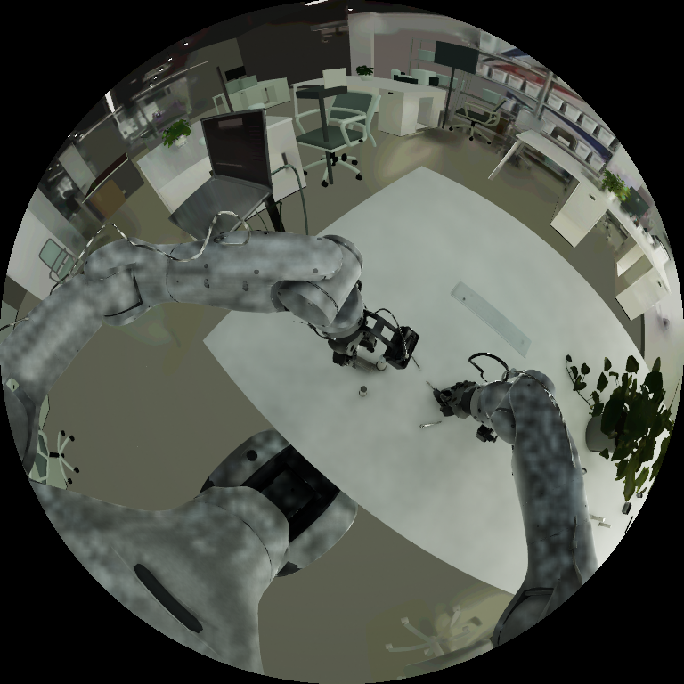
How distant is the laptop at pixel (223, 190) from the potted plant at pixel (596, 420)?
They're about 142.5 cm apart.
What is the true 3D distance from the spot at pixel (492, 297) to the spot at pixel (294, 423)?
Somewhere around 65.7 cm.
How far away does the laptop at pixel (223, 190) sit from the point where this was shot?
Roughly 60.3 cm from the viewpoint.
Could you estimate how far the spot at pixel (473, 337) is from the camera?
Approximately 56.5 cm.
How far back from the lens is the potted plant at pixel (596, 420)?
That's 39.7 cm.
